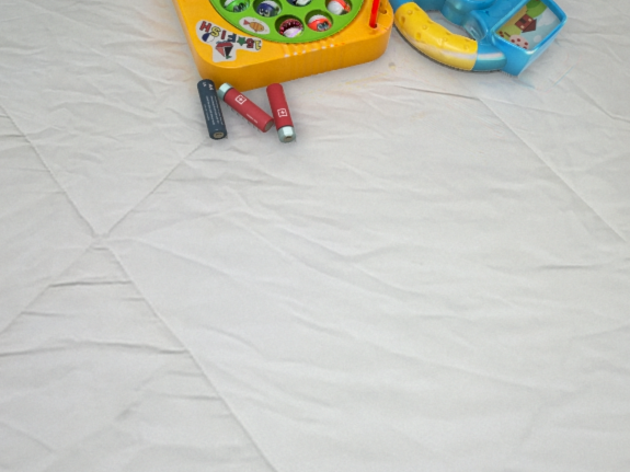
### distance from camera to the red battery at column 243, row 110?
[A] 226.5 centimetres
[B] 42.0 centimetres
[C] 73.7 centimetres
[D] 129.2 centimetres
B

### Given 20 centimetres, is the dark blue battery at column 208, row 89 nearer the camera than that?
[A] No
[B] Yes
A

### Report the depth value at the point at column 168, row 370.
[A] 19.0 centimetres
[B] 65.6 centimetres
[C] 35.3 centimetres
C

